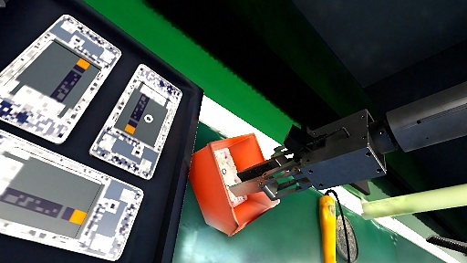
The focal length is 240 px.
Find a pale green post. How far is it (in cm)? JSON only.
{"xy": [441, 202], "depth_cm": 69.9}
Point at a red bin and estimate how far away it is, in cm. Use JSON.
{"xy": [205, 163], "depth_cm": 35.9}
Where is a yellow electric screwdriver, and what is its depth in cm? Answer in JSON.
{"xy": [330, 214], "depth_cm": 61.0}
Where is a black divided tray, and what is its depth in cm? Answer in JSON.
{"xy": [150, 238], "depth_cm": 28.8}
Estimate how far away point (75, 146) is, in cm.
26.9
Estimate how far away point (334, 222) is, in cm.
60.1
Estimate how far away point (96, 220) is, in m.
0.252
